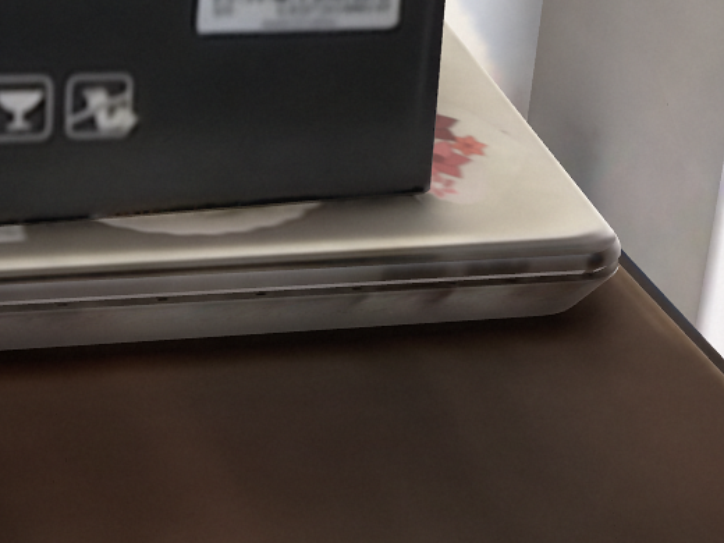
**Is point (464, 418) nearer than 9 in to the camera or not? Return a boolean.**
False

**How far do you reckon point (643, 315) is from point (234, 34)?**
Approx. 4.2 in.

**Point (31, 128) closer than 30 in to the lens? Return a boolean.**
True

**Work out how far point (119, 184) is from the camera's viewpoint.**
Approx. 18.6 in.

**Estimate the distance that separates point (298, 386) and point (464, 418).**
Approx. 1.3 in.

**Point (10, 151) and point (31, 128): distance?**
Approx. 0.2 in.

